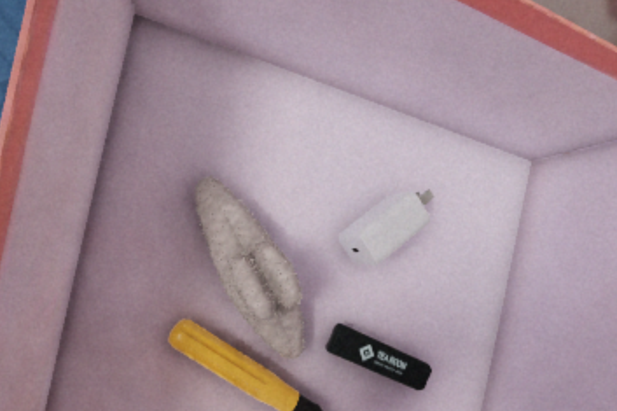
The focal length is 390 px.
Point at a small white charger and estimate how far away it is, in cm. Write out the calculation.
Location: (376, 224)
Opposite edges: (349, 256), (431, 192)
Apparent span = sqrt((431 - 349)**2 + (256 - 192)**2) = 104 px
Real span ~ 6.6 cm
Depth = focal length * real span / apparent span = 390 * 6.6 / 104 = 24.8 cm
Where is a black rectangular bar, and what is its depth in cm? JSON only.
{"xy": [416, 373], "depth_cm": 26.9}
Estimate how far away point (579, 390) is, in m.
0.241
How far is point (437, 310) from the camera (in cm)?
29.2
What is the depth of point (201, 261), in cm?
23.9
